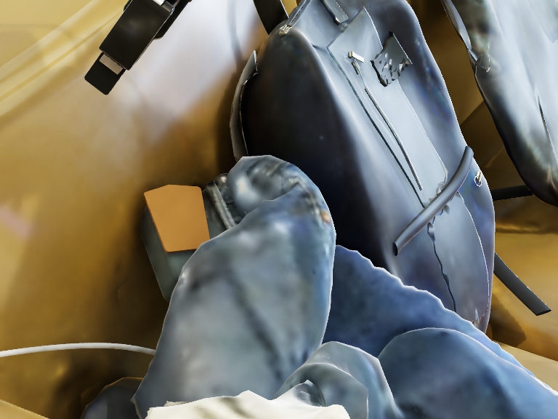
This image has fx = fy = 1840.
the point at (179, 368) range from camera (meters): 1.42
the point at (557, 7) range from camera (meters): 2.11
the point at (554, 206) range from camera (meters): 2.04
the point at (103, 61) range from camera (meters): 1.32
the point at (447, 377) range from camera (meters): 1.52
